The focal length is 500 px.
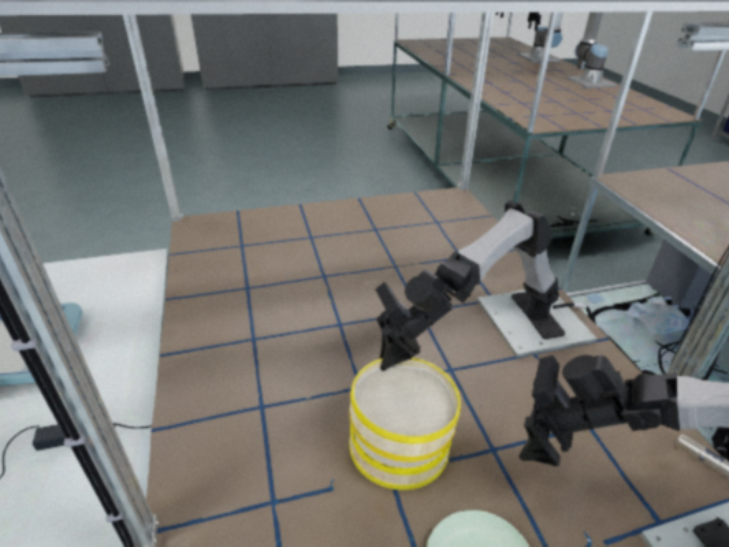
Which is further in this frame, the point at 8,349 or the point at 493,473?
the point at 8,349

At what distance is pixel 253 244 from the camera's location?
1767 mm

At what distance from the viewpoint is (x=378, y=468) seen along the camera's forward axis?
1.003m

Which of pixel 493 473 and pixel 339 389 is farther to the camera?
pixel 339 389

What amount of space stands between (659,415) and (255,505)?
747 mm

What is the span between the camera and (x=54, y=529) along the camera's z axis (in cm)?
104.5

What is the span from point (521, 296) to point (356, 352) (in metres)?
0.545

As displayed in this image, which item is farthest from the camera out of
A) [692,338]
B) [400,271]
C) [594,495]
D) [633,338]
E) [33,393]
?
[633,338]

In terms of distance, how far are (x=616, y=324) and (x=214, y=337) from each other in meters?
2.036

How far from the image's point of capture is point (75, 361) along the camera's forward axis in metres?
0.690

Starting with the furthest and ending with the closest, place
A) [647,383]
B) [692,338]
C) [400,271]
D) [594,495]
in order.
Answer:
[400,271]
[692,338]
[594,495]
[647,383]

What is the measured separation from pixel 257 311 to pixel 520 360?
75.0 cm

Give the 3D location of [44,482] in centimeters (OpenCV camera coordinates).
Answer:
(-69.6, 45.4, 113.0)

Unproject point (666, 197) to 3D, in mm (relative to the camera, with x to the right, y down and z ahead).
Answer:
(1304, -327, 2116)

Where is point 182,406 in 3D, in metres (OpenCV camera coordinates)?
(-0.423, 0.311, 1.194)

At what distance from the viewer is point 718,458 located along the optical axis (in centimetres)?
104.7

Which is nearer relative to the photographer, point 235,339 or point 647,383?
point 647,383

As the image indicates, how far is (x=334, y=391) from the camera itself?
123.3cm

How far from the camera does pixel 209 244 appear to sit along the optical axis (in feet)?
5.783

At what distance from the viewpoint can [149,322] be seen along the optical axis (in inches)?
61.27

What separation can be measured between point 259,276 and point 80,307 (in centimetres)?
53.0

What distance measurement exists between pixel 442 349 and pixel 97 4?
43.36 inches

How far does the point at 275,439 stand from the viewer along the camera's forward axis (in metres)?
1.122
